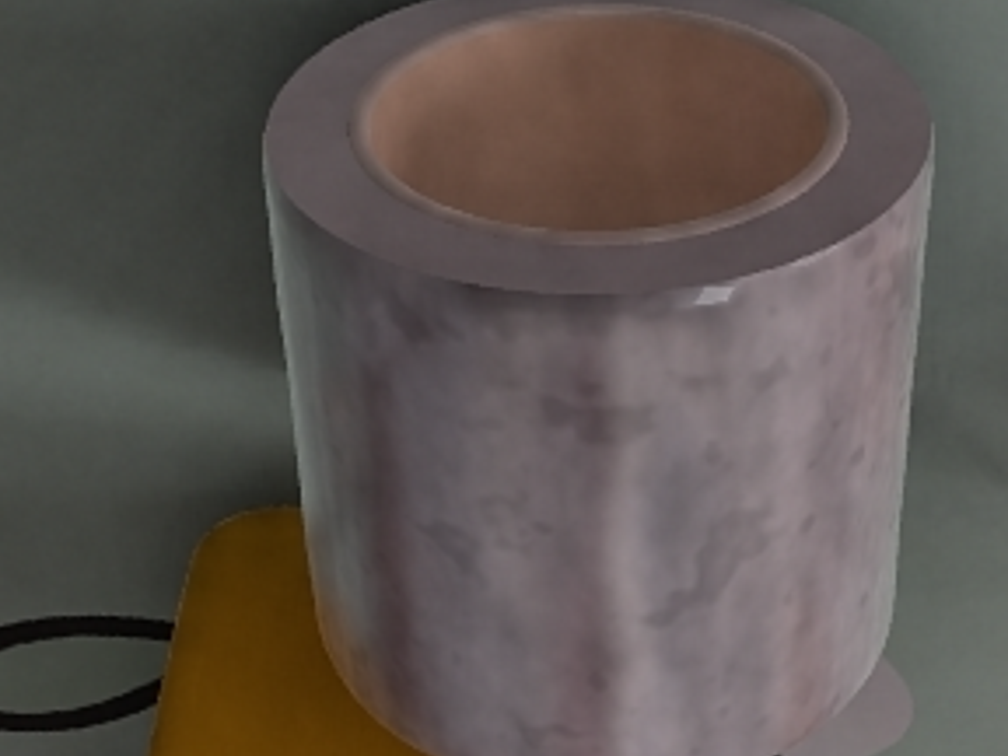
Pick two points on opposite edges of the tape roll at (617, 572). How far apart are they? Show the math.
Actual size ≈ 4.2 cm
Edges: (290, 385), (912, 385)
Size in pixels = 912 - 290 = 622 px
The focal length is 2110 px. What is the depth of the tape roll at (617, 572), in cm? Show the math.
Distance from the camera = focal length * actual size / size in pixels = 2110 * 4.2 / 622 = 14.2 cm
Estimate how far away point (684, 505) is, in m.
0.136
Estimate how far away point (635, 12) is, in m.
0.157
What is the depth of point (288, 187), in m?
0.137
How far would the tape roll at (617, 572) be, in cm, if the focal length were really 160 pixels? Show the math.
Distance from the camera = focal length * actual size / size in pixels = 160 * 4.2 / 622 = 1.1 cm
